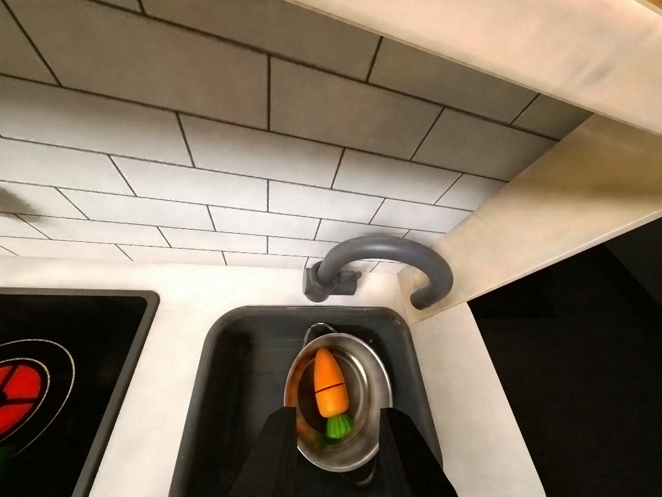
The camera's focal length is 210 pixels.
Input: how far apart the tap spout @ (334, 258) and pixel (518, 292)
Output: 1422 millimetres
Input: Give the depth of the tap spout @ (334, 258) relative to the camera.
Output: 192 millimetres
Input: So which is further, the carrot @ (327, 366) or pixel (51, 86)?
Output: the carrot @ (327, 366)
